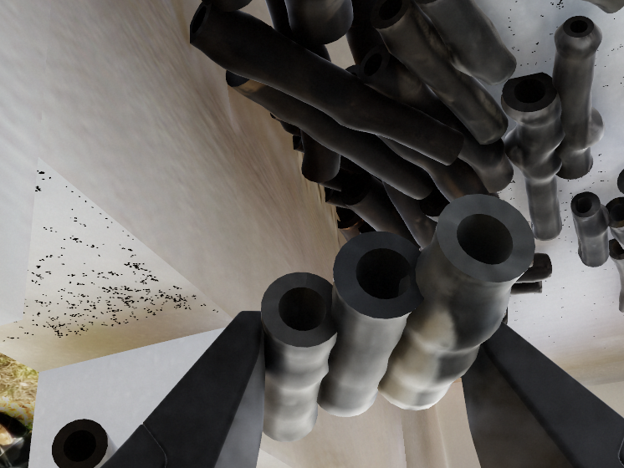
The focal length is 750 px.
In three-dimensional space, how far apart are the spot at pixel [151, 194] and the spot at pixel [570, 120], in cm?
about 14.6 cm
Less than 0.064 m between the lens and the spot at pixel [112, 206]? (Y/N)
N
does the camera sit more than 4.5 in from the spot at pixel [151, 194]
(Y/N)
Y
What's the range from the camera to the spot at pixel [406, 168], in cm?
about 26.1 cm
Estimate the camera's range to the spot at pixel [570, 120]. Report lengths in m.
about 0.239 m
